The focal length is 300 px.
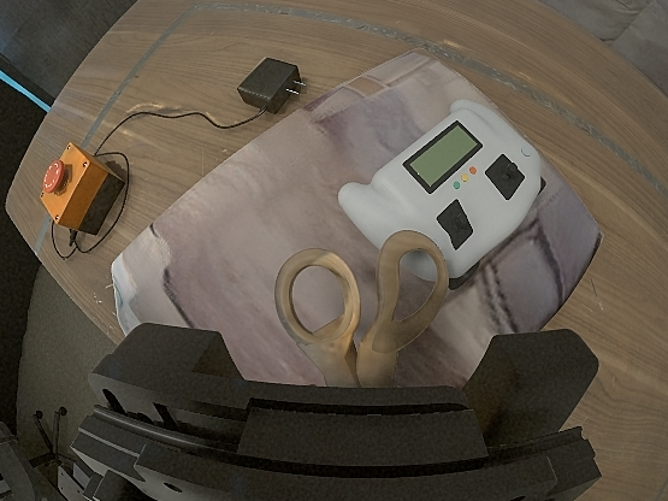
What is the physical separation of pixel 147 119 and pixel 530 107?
46.1cm

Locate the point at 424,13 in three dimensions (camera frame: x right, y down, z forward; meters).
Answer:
(0.118, -0.317, 0.306)

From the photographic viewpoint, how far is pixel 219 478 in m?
0.024

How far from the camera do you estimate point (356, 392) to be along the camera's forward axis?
0.116 ft

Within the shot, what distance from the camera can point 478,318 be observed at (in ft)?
0.711

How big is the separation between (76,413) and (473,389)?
2036 mm

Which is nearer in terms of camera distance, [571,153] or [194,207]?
[194,207]

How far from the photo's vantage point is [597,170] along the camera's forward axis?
0.827 ft

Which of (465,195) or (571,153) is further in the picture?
(571,153)

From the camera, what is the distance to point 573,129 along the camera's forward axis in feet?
0.863

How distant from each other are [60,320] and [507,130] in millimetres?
2029

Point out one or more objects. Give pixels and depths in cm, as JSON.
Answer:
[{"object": "scissors", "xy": [383, 349], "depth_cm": 14.2}, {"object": "white controller", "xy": [438, 180], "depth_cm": 18.3}, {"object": "orange button box", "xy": [93, 184], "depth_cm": 24.7}]

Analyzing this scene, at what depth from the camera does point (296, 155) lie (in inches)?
9.44

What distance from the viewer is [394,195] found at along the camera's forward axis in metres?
0.185

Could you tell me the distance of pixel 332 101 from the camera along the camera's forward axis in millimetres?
248

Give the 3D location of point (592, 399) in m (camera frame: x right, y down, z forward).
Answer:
(0.275, 0.158, 0.210)

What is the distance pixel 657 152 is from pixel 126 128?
75.7cm

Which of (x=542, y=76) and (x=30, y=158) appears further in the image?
(x=30, y=158)
